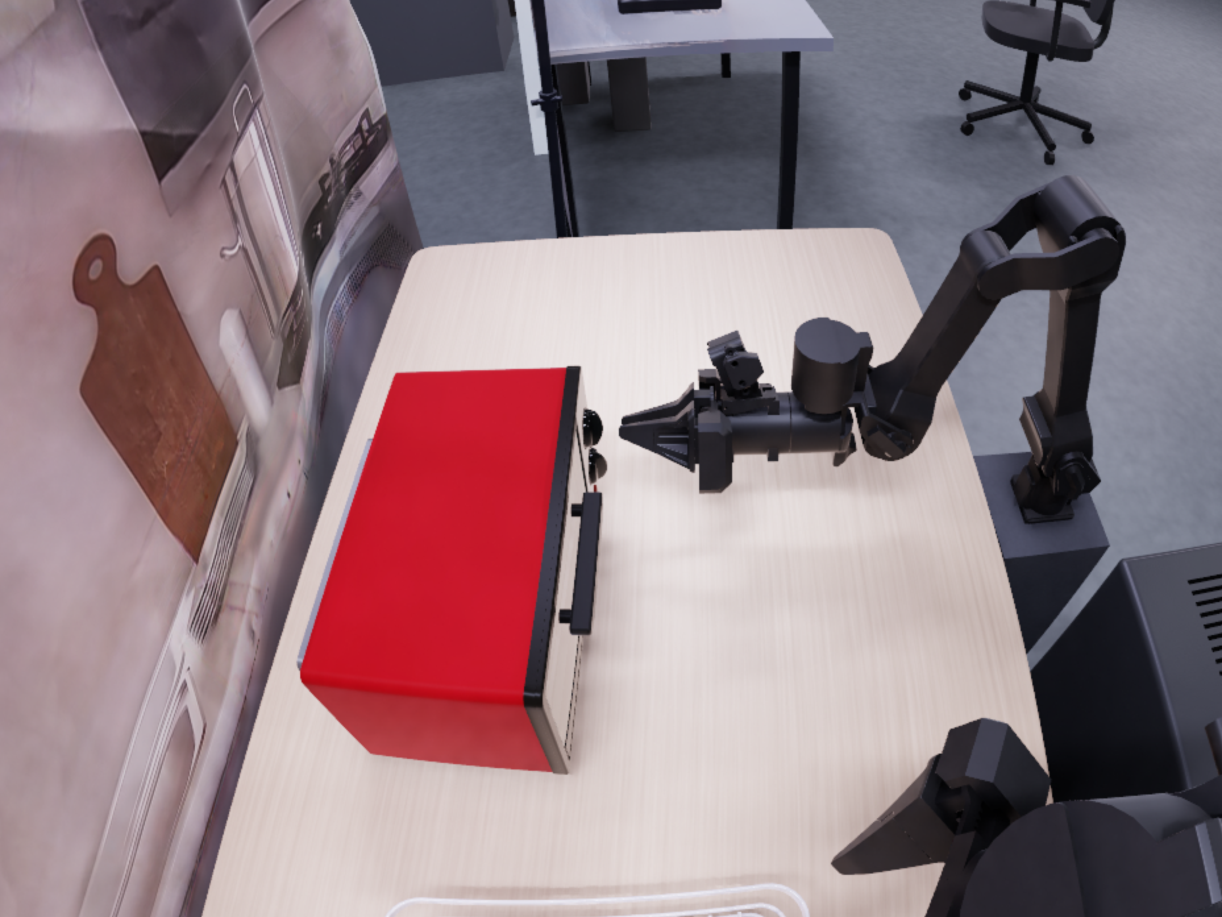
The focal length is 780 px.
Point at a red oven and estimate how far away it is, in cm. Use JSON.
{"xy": [458, 643], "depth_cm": 52.4}
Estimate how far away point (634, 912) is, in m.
0.519
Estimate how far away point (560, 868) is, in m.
0.557
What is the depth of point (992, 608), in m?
0.644
